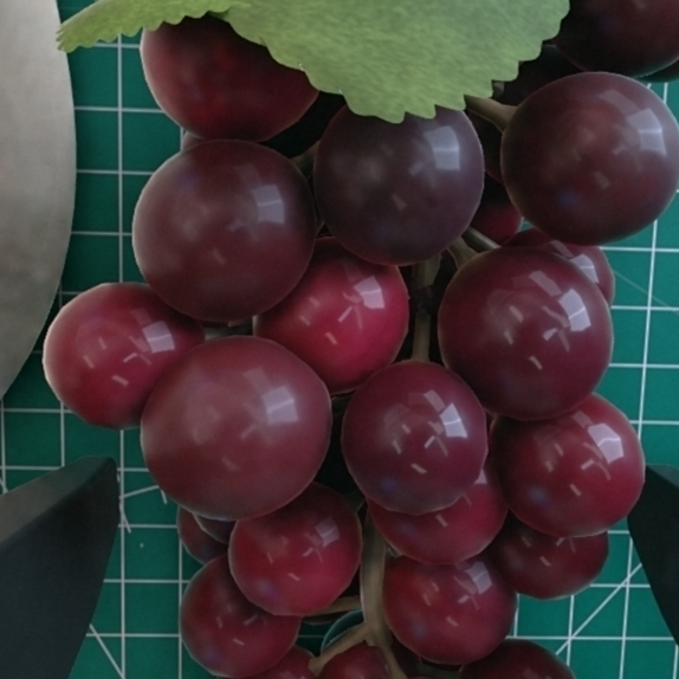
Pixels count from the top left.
Question: Find the depth of the point at (433, 306). No need to be exact.
Answer: 9 cm

Question: Find the depth of the point at (429, 441). No need to be exact.
Answer: 7 cm

Question: Find the depth of the point at (299, 75). No need to be exact.
Answer: 7 cm

Question: Find the depth of the point at (68, 65). No need to be exact.
Answer: 12 cm

Question: Find the depth of the point at (613, 159). No need to be exact.
Answer: 7 cm

Question: Find the depth of the point at (648, 505). No need to be exact.
Answer: 10 cm

